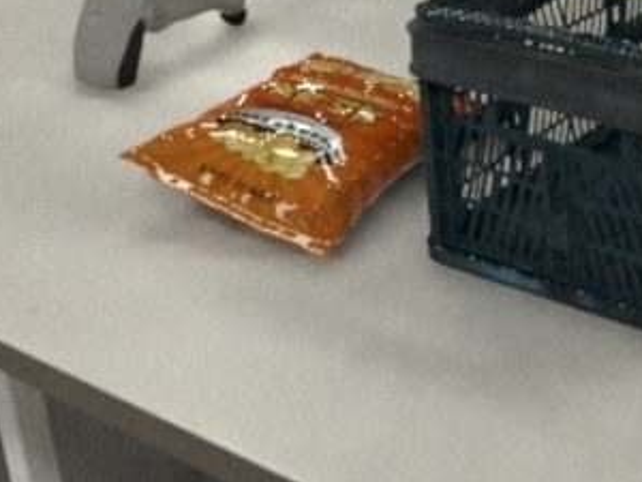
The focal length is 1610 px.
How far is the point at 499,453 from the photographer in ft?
2.65

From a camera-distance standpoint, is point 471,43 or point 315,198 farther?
point 315,198

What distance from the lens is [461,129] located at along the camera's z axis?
0.97m

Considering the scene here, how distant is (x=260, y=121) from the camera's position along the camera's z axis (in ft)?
3.54

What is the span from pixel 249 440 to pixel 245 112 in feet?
1.03

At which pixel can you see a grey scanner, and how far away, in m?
[108, 26], 1.277 m

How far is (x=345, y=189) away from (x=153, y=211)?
148mm

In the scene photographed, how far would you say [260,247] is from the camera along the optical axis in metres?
1.03

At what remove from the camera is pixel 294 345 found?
91.8cm

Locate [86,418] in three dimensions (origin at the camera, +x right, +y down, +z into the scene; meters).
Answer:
(-0.326, 0.247, 2.266)

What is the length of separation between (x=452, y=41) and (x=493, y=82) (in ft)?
0.11

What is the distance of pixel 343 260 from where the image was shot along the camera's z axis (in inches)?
39.41

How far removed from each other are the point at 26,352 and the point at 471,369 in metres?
0.26

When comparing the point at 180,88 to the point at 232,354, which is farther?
the point at 180,88

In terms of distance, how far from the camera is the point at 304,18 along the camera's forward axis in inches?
55.00

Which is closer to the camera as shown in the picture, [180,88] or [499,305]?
[499,305]

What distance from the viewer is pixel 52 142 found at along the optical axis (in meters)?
1.21

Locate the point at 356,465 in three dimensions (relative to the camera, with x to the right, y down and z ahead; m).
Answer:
(0.018, 0.112, 0.810)
